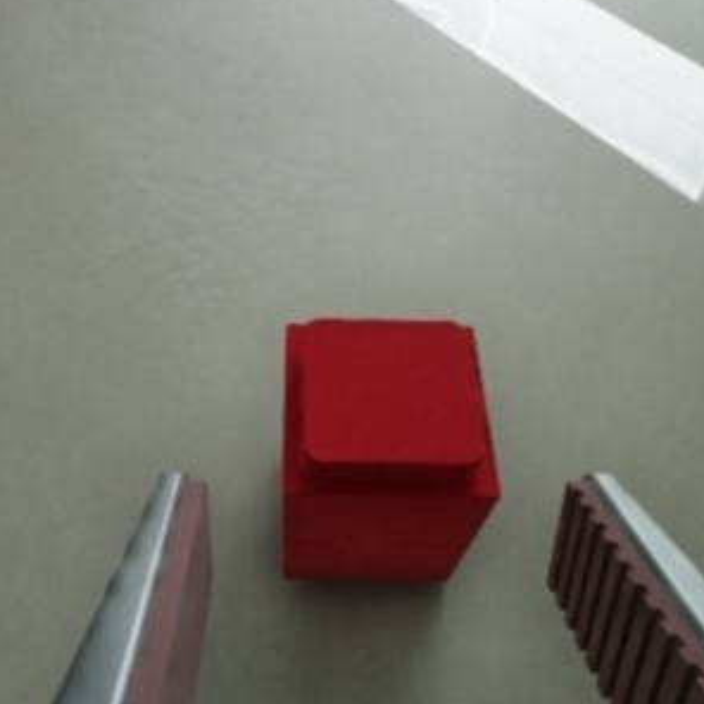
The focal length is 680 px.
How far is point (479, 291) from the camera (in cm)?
17.1
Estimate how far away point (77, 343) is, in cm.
16.2
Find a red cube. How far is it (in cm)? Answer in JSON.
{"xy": [405, 476], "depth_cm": 9.9}
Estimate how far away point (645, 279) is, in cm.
17.3
